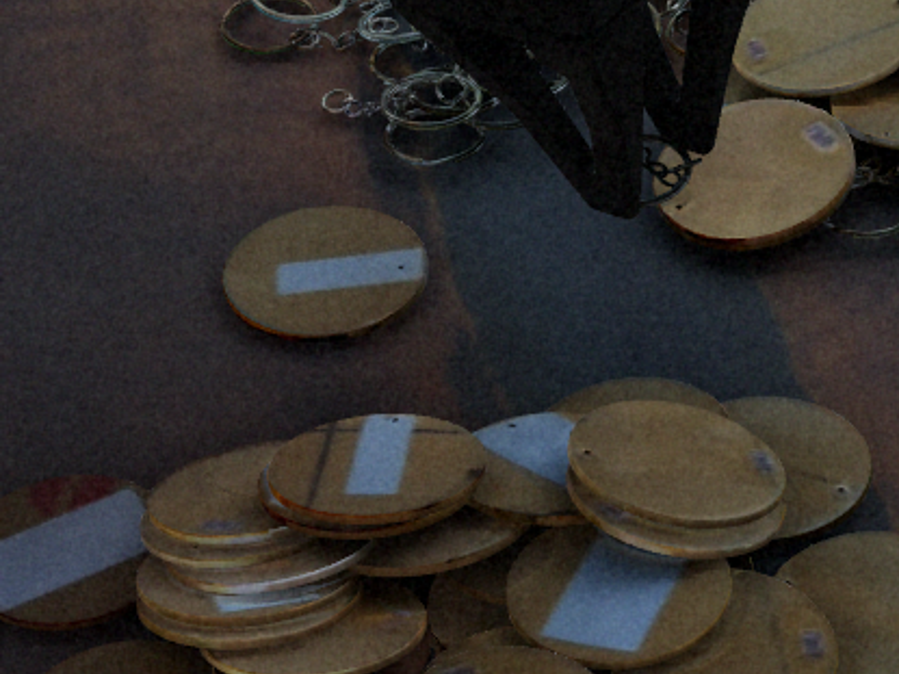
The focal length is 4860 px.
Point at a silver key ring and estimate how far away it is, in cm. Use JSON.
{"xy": [683, 180], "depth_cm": 117.7}
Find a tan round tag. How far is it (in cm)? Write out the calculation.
Position in the image: (310, 289)
Opposite edges: (223, 274), (428, 274)
Apparent size = 428 - 223 = 205 px
Actual size ≈ 5.1 cm
Depth = focal length * actual size / apparent size = 4860 * 5.1 / 205 = 120.9 cm
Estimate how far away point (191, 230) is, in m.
1.216
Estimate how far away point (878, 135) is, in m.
1.216
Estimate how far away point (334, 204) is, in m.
1.222
